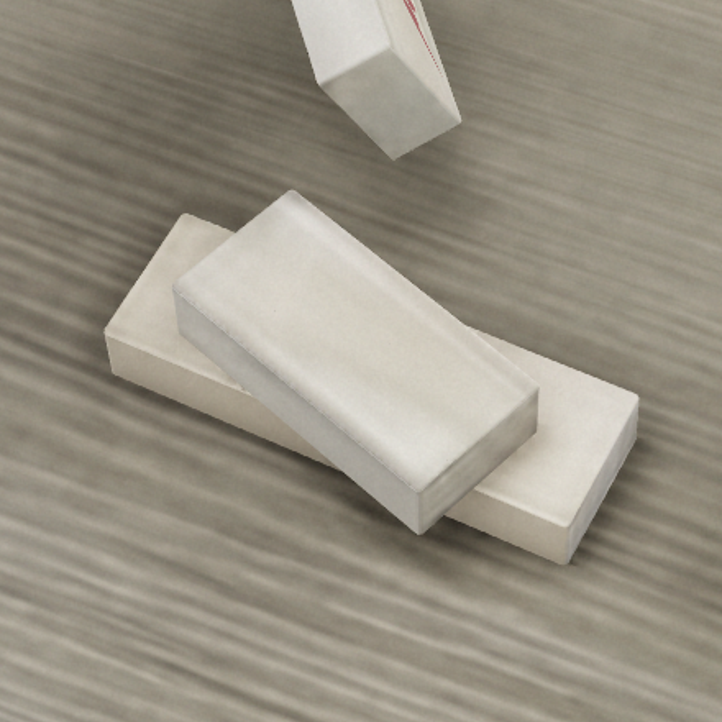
> Compute the depth of the light wooden block at (342, 23) in camera coordinates.
approx. 48.9 cm
> I'd like the distance from the camera to the surface at (363, 12).
approx. 48.8 cm
> From the camera, how far is the surface at (575, 543)?
approx. 48.6 cm
> How far does the camera sit from the surface at (130, 378)?
approx. 50.9 cm
> dist the light wooden block at (342, 23) to the surface at (309, 310)?
approx. 5.0 cm
> Guess how far the surface at (309, 310) is from the lens.
approx. 48.3 cm
